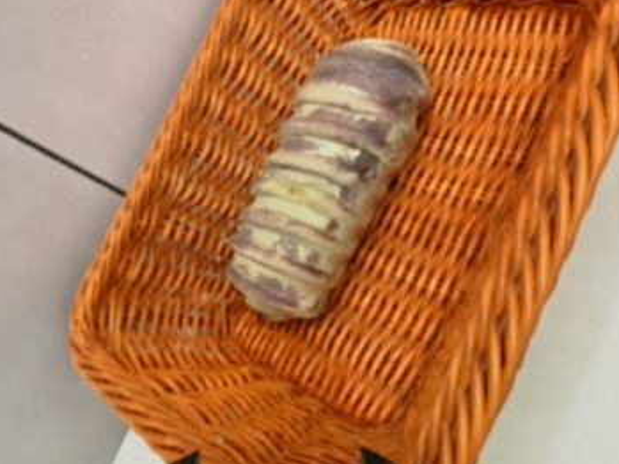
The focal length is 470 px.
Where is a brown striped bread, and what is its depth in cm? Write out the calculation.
Pixel: (281, 270)
Edge pixels: (259, 311), (394, 40)
Apparent size = sqrt((394 - 259)**2 + (311 - 40)**2) = 303 px
True size ~ 15.0 cm
Depth = focal length * true size / apparent size = 470 * 15.0 / 303 = 23.3 cm
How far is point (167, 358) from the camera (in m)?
0.24
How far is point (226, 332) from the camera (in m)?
0.27
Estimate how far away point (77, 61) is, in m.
0.23
